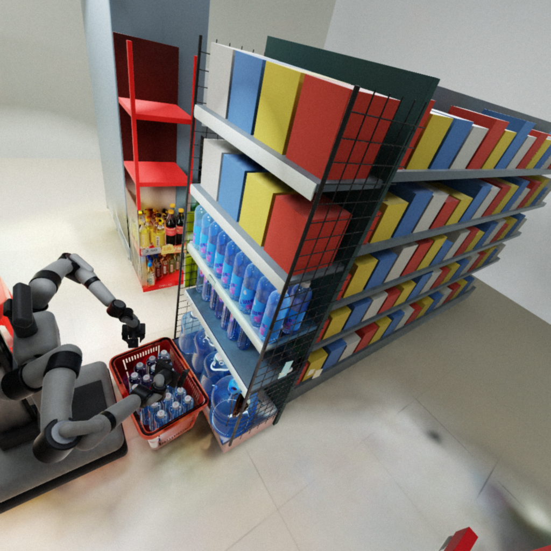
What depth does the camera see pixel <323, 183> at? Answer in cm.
Approx. 66.3 cm.
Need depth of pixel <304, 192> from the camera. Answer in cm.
Approx. 71.1 cm.
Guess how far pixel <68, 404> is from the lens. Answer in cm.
Approx. 80.6 cm.
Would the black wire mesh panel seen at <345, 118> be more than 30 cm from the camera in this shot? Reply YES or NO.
YES.
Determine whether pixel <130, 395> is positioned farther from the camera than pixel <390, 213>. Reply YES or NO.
NO.
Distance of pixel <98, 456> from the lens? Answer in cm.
Approx. 125.1 cm.
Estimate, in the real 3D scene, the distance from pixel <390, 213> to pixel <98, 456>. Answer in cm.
Approx. 155.9 cm.
